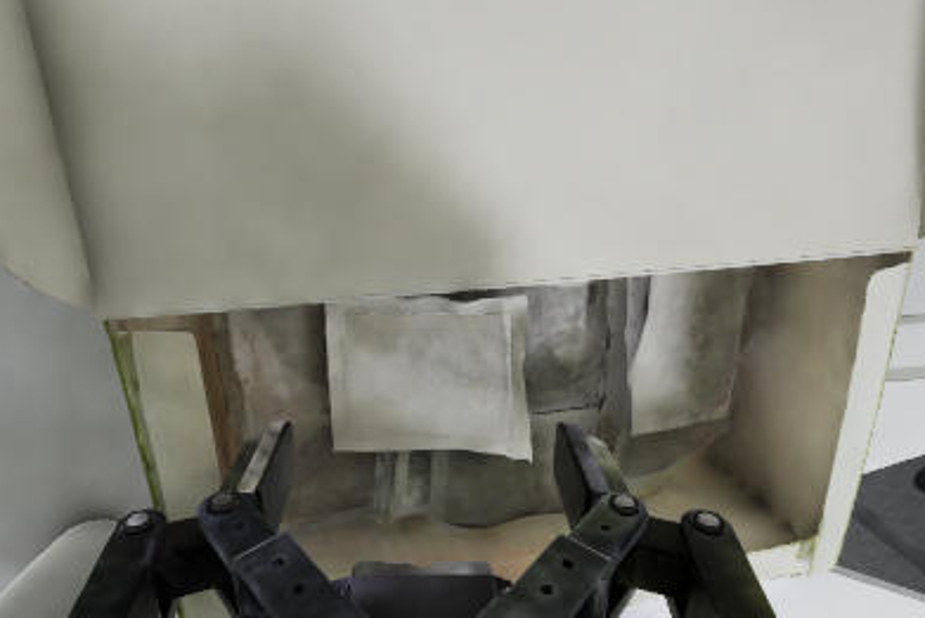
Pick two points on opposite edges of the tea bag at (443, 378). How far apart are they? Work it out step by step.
Real size ≈ 7.4 cm
Opposite edges: (328, 381), (522, 377)
Size in the image = sqrt((522 - 328)^2 + (381 - 377)^2) = 194 px
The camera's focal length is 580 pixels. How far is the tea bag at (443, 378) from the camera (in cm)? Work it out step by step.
Distance from the camera = focal length * real size / size in the image = 580 * 7.4 / 194 = 22.1 cm
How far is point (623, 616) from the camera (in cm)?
59.7
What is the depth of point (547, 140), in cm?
15.7
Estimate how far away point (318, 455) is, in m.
0.245
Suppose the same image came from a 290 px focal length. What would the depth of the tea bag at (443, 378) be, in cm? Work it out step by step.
Distance from the camera = focal length * real size / size in the image = 290 * 7.4 / 194 = 11.1 cm
